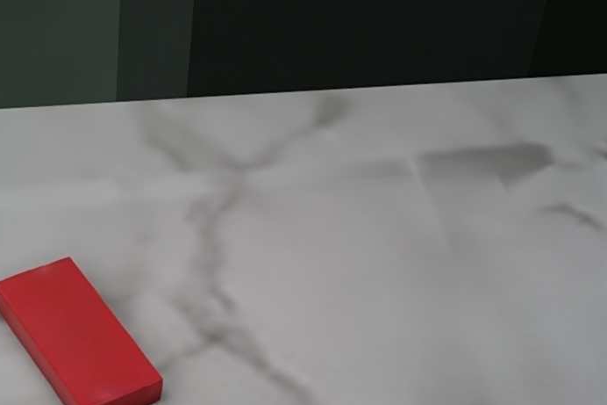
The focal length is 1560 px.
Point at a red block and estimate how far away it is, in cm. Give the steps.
Pixel: (67, 307)
Edge pixels: (38, 369), (114, 315)
Size in pixels = √((114 - 38)² + (369 - 315)²) = 93 px
Physical size ≈ 2.0 cm
Depth = focal length × physical size / size in pixels = 1560 × 2.0 / 93 = 33.5 cm
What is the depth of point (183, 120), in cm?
41.0
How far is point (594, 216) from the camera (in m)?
0.398
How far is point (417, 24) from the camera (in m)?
0.597
